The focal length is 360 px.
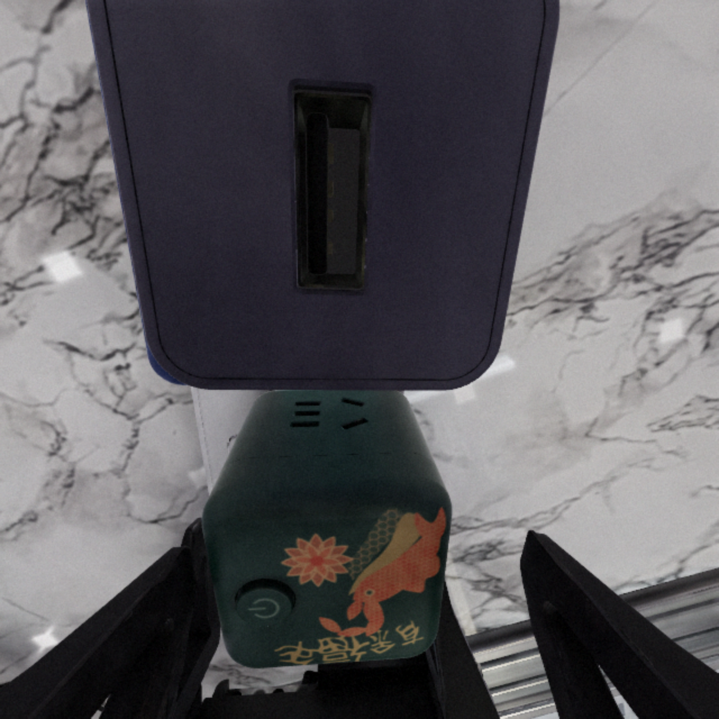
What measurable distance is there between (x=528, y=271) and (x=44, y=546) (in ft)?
0.90

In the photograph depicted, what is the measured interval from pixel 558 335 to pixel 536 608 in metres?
0.11

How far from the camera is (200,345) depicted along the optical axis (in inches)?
1.06

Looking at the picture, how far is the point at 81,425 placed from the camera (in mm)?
164

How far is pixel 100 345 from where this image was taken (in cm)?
15.2

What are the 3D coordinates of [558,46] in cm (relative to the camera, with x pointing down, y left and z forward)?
(-10.9, -6.9, 12.4)

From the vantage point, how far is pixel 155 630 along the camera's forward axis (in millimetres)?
74

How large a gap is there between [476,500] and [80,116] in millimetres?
236

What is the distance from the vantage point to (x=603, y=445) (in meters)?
0.18

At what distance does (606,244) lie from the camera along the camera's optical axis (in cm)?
14.8

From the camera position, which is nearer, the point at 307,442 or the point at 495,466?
the point at 307,442

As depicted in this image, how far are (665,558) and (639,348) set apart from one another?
0.472 feet

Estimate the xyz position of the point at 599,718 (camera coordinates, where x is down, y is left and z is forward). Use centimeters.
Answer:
(7.1, -4.8, 7.1)

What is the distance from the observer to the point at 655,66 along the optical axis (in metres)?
0.13

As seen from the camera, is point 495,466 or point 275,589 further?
point 495,466

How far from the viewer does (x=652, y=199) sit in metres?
0.14

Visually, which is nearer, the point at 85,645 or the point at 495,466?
the point at 85,645
